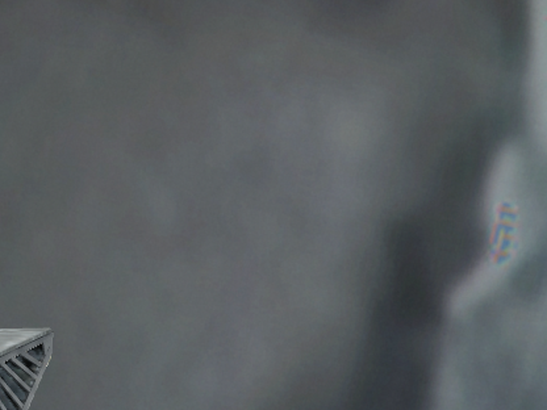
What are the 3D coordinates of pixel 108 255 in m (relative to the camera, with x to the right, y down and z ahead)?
(-0.056, 0.017, 0.347)

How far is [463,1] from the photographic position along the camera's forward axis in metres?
0.374

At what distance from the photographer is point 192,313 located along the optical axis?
0.356 m

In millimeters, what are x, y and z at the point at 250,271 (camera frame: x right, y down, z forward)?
(-8, 24, 360)

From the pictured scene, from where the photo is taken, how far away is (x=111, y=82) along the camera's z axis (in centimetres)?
34.3

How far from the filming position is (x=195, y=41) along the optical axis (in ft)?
1.147

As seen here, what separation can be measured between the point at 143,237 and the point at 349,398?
9.8 centimetres

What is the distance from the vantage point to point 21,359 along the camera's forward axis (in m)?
0.180

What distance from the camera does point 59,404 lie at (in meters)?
0.346

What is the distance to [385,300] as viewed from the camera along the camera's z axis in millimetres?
374

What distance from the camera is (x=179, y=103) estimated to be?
35.0 centimetres

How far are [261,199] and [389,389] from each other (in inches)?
3.48

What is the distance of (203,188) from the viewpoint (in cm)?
35.4

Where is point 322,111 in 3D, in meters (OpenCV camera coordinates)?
(0.018, -0.034, 0.363)
